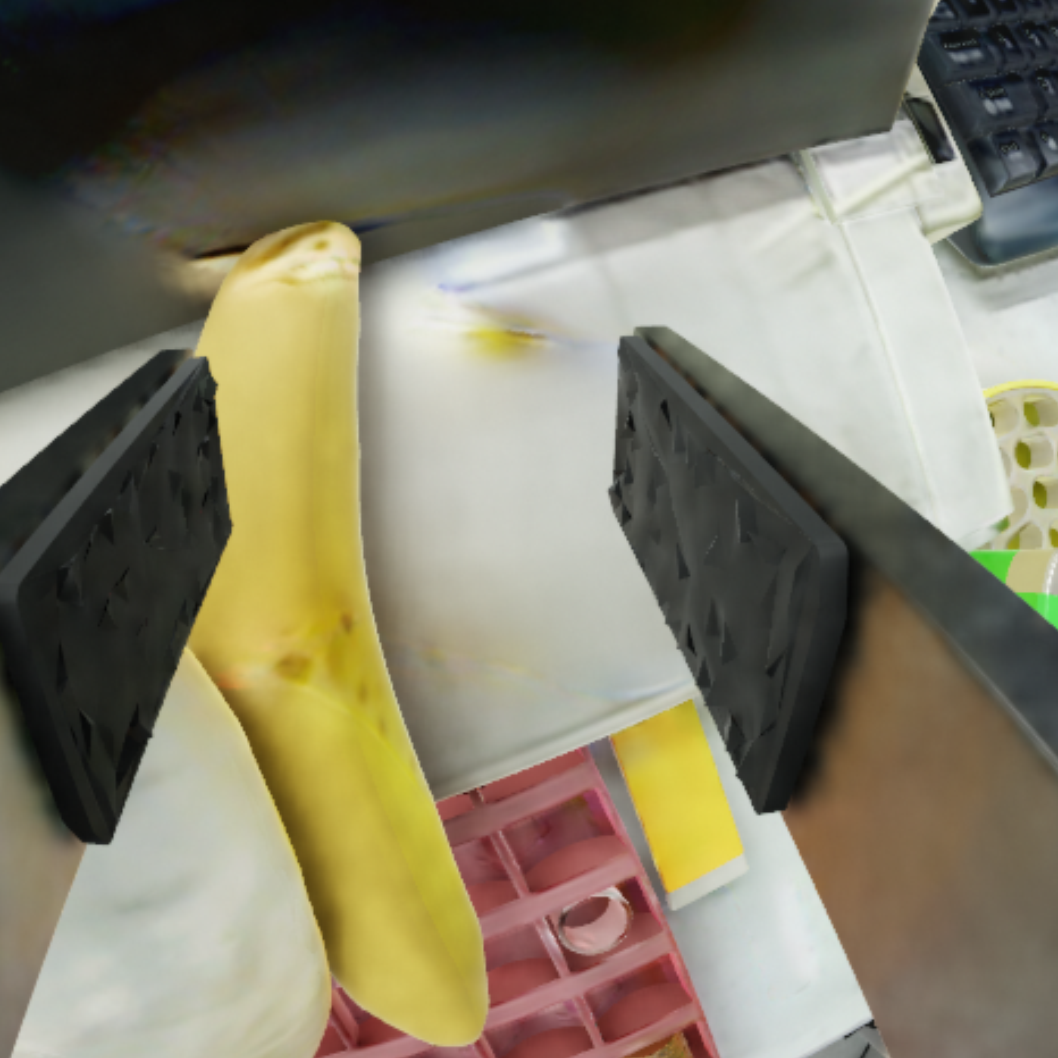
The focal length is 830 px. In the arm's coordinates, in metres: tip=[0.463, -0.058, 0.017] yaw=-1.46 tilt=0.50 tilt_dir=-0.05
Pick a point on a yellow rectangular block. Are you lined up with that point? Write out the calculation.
Yellow rectangular block: pixel (693, 845)
Going straight down, the gripper lands at: (396, 479)
Error right in the picture ≈ 0.079 m
Error up in the picture ≈ -0.103 m
Picture right, in the arm's axes = (cos(yaw), sin(yaw)) = (cos(-1.46), sin(-1.46)) = (0.111, -0.994)
Picture up, in the arm's axes = (-sin(yaw), cos(yaw)) = (0.994, 0.111)
Move = error right · picture right + error up · picture up = 0.079 · (0.111, -0.994) + (-0.103) · (0.994, 0.111) = (-0.094, -0.090) m
Goal = tip + move = (0.463, -0.058) + (-0.094, -0.090) = (0.369, -0.148) m
Distance to move = √((-0.094)² + (-0.090)²) = 0.130 m
Lined up (within 0.02 m)? 0.130 ≥ 0.02, so no
